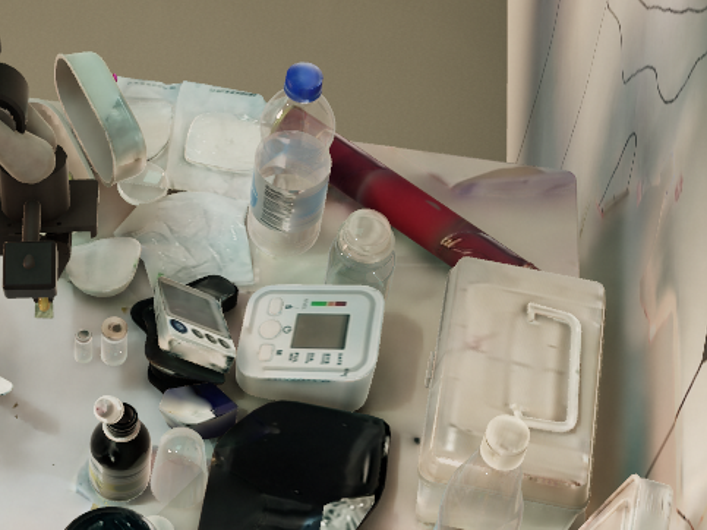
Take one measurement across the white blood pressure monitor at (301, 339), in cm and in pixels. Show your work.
Actual size ≈ 12.6 cm
Opposite edges: (241, 331), (379, 351)
Size in the image = √((379 − 241)² + (351 − 331)²) = 139 px
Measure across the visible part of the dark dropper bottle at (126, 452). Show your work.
Actual size ≈ 5.1 cm
Opposite edges: (89, 452), (151, 452)
Size in the image = 151 − 89 = 62 px
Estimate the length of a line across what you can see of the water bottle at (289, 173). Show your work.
Actual size ≈ 6.8 cm
Opposite edges: (253, 168), (329, 180)
Size in the image = √((329 − 253)² + (180 − 168)²) = 77 px
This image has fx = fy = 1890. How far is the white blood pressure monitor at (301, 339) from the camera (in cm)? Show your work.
Distance = focal length × actual size ÷ size in the image = 1890 × 12.6 ÷ 139 = 171.3 cm
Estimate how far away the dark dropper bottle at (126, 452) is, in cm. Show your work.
Distance = focal length × actual size ÷ size in the image = 1890 × 5.1 ÷ 62 = 155.5 cm
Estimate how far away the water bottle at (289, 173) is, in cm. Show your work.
Distance = focal length × actual size ÷ size in the image = 1890 × 6.8 ÷ 77 = 166.9 cm
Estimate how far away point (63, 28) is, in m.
2.92
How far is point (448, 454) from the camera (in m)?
1.51
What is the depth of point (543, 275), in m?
1.63
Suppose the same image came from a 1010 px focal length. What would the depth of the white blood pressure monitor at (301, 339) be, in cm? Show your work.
Distance = focal length × actual size ÷ size in the image = 1010 × 12.6 ÷ 139 = 91.6 cm
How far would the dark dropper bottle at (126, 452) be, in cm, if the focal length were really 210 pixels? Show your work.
Distance = focal length × actual size ÷ size in the image = 210 × 5.1 ÷ 62 = 17.3 cm
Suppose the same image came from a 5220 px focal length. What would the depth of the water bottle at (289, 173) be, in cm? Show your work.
Distance = focal length × actual size ÷ size in the image = 5220 × 6.8 ÷ 77 = 461.0 cm
